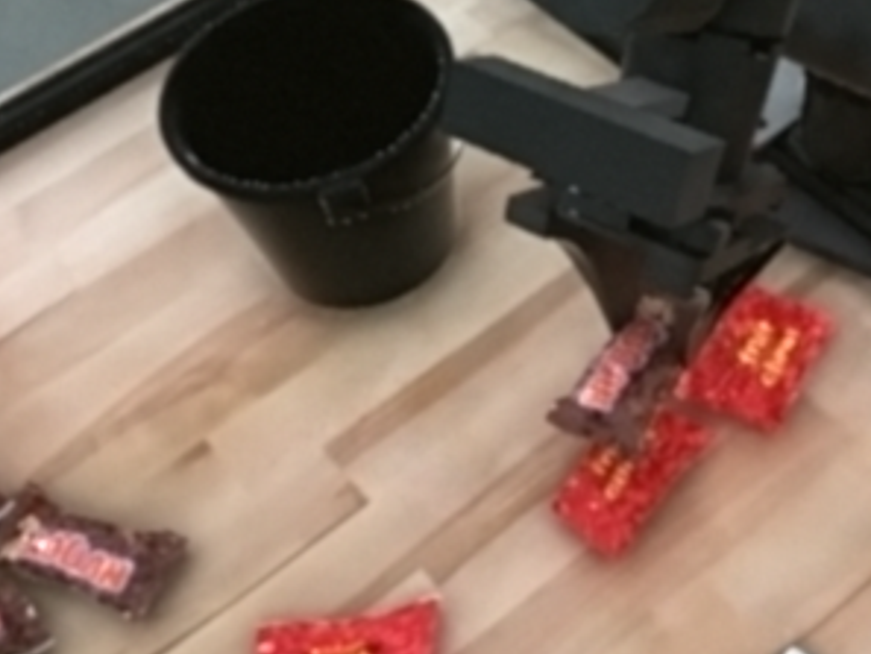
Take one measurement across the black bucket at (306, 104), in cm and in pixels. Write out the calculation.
Actual span ≈ 16.7 cm
Edges: (233, 8), (451, 252)
Apparent span = sqrt((451 - 233)^2 + (252 - 8)^2) = 327 px
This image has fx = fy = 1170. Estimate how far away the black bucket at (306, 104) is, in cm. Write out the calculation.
Distance from the camera = focal length * actual span / apparent span = 1170 * 16.7 / 327 = 59.8 cm
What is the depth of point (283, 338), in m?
0.631
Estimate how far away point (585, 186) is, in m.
0.370
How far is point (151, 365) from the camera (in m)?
0.631
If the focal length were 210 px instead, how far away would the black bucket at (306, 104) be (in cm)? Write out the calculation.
Distance from the camera = focal length * actual span / apparent span = 210 * 16.7 / 327 = 10.7 cm
